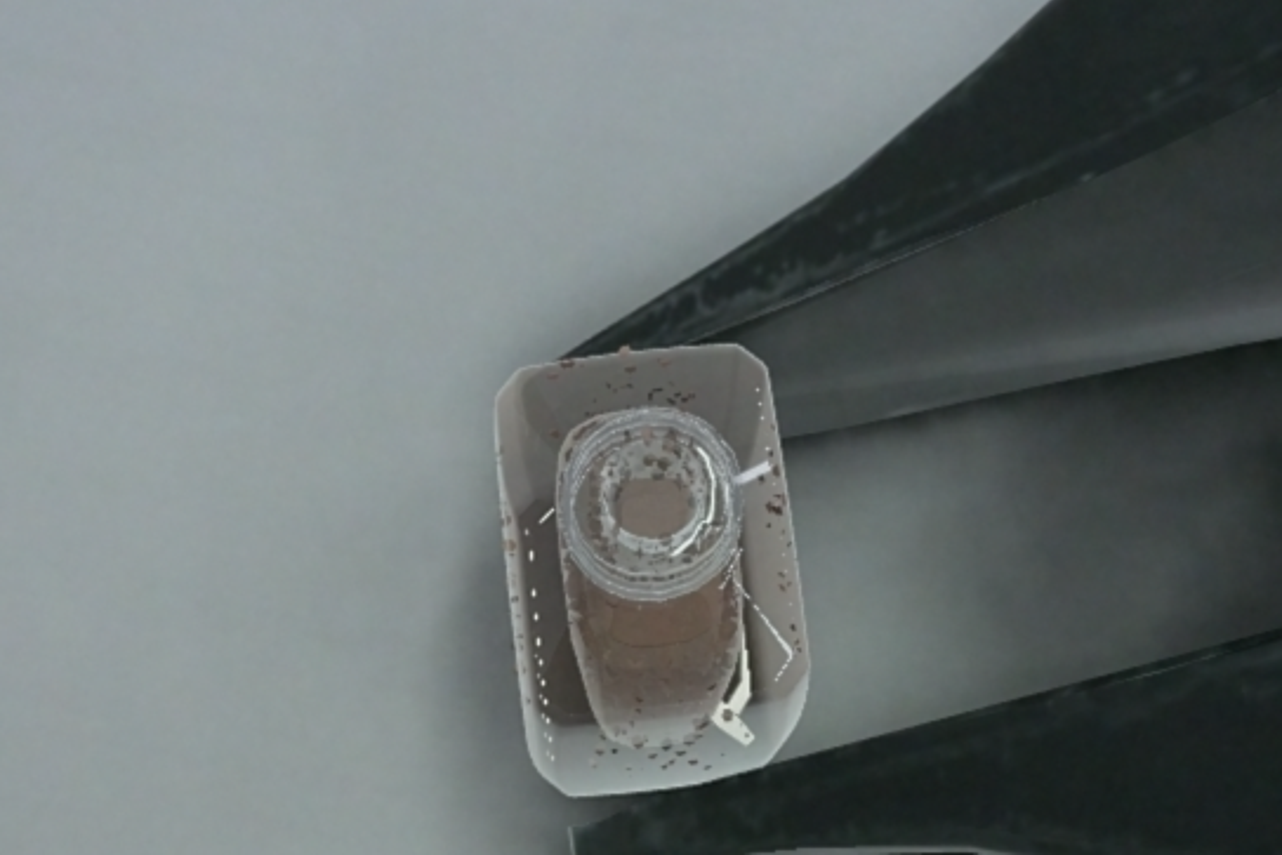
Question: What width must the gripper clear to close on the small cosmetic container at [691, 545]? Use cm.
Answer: approx. 2.0cm

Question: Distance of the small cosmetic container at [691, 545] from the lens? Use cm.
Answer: approx. 16.9cm

